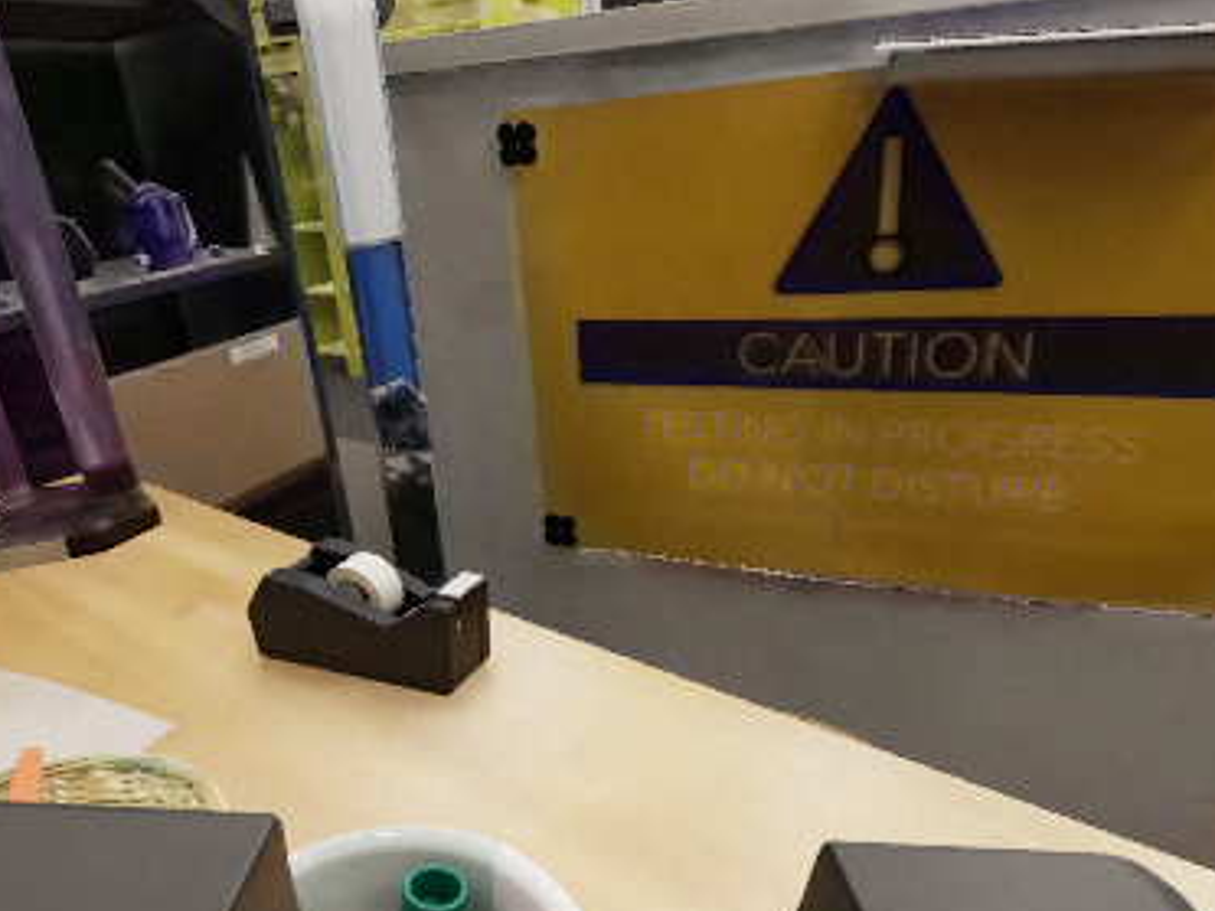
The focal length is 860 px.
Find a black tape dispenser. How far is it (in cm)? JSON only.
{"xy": [442, 635], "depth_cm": 45.4}
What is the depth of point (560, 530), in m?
1.305
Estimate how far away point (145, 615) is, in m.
0.590
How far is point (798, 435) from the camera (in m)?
1.091
